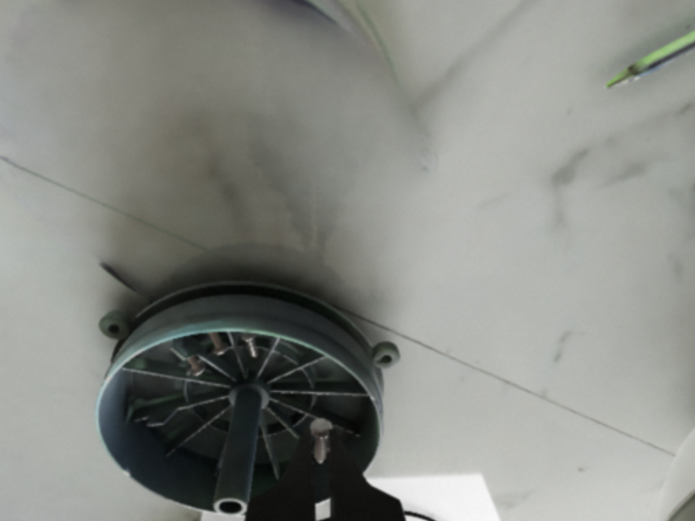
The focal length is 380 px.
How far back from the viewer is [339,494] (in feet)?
0.237

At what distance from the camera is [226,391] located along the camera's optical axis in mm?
157

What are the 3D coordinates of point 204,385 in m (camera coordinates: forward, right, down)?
(0.157, -0.062, 0.055)

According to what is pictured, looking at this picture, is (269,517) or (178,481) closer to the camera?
(269,517)

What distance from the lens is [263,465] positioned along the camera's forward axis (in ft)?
0.585

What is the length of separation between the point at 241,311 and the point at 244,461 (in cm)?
5.3

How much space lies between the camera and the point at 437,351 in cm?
16.4

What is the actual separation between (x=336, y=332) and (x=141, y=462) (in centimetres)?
10.3

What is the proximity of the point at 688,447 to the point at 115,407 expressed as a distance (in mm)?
228

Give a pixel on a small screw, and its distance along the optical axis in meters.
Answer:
(320, 450), 0.105 meters

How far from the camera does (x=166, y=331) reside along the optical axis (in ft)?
0.375

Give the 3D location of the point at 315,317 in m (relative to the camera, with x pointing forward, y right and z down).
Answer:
(0.130, -0.011, 0.020)

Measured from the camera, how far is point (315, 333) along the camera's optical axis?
0.123 m

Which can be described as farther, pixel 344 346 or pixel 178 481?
pixel 178 481

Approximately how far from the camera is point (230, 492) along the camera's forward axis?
0.377 feet

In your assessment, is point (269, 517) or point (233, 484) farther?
point (233, 484)

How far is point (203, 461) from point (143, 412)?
0.041 metres

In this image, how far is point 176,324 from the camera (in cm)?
11.6
